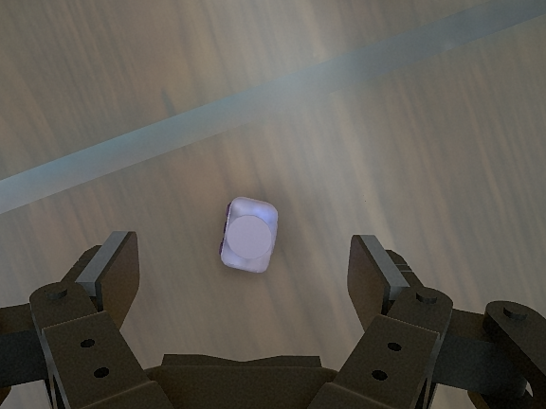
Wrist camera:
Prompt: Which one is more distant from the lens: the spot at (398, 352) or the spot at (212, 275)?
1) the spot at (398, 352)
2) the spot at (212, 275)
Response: 2)

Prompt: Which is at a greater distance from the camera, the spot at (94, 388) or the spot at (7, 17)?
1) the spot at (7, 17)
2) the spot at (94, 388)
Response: 1)

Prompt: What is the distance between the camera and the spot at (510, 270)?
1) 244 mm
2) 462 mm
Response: 1)

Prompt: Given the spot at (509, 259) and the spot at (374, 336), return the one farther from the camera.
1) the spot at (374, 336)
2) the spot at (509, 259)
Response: 2)

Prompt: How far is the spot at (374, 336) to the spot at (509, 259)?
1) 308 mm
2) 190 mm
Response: 2)

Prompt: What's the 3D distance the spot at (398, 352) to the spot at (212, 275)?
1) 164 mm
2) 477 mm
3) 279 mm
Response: 1)

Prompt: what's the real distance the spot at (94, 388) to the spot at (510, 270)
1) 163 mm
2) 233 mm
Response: 2)

